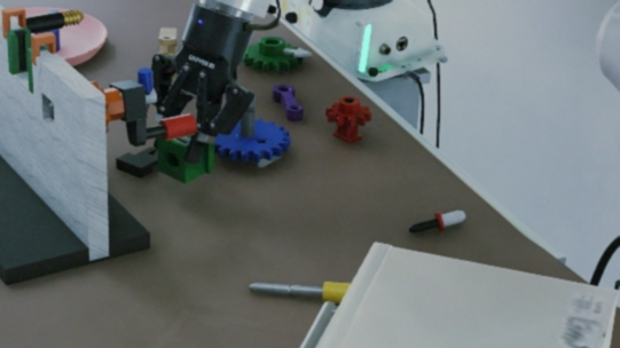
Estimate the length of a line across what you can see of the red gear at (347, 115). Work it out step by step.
Actual size ~ 5.6 cm
Edge pixels: (337, 137), (356, 98)
Apparent size = sqrt((356 - 337)**2 + (137 - 98)**2) = 43 px
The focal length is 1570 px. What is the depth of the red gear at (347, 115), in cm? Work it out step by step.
Depth = focal length * actual size / apparent size = 1570 * 5.6 / 43 = 204.5 cm
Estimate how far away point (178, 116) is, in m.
1.73
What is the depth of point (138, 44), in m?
2.24
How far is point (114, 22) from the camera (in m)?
2.31
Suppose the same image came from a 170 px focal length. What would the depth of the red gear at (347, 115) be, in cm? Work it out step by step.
Depth = focal length * actual size / apparent size = 170 * 5.6 / 43 = 22.1 cm
